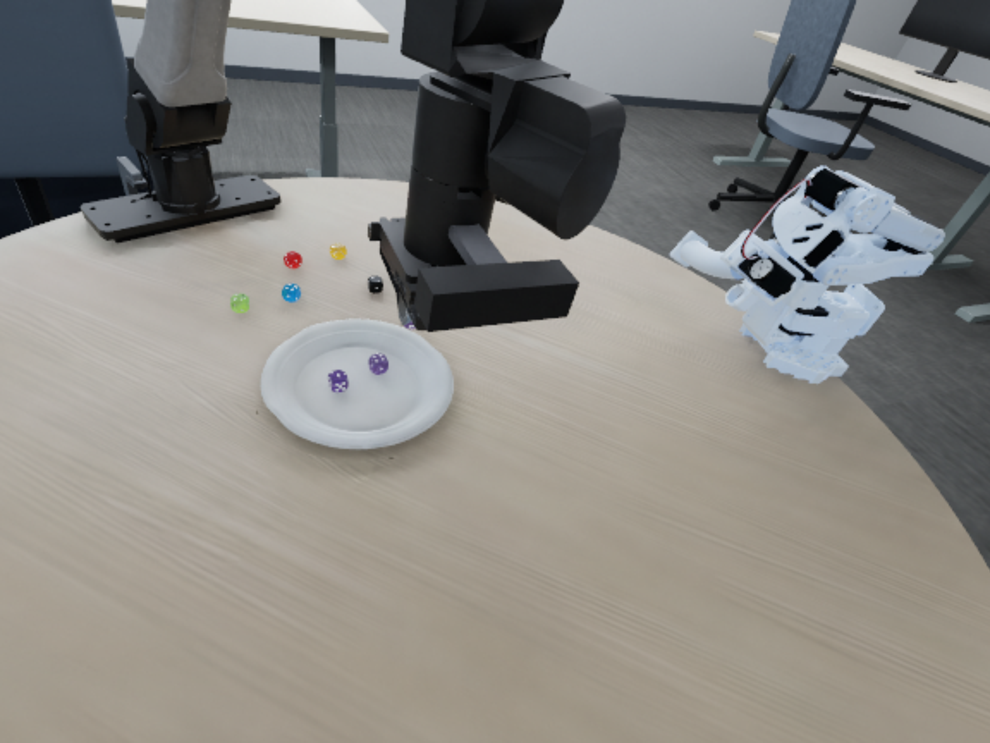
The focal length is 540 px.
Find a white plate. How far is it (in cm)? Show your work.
Position in the image: (299, 406)
Edge pixels: (261, 384), (453, 384)
Span in pixels = 453 - 261 = 192 px
Real span ≈ 15.5 cm
Distance from the camera = focal length · real span / span in pixels = 540 · 15.5 / 192 = 43.6 cm
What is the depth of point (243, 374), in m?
0.457
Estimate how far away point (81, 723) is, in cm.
26.5
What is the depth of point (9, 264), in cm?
51.5
